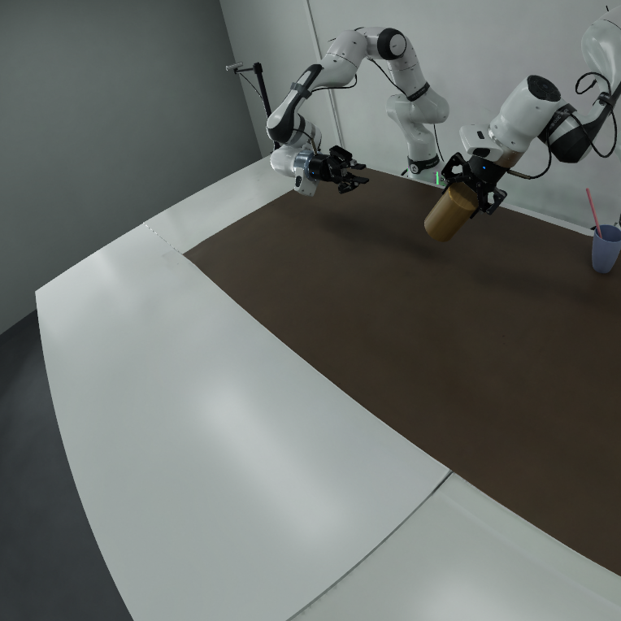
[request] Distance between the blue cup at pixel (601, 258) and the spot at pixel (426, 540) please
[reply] About 75.1 centimetres, straight-line.
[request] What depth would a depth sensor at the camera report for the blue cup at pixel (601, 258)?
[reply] Roughly 80.9 centimetres.
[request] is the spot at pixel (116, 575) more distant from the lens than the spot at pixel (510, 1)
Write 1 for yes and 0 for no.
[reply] 0
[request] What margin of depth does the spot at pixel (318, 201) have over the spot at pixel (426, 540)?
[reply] It's 89.4 centimetres deeper.
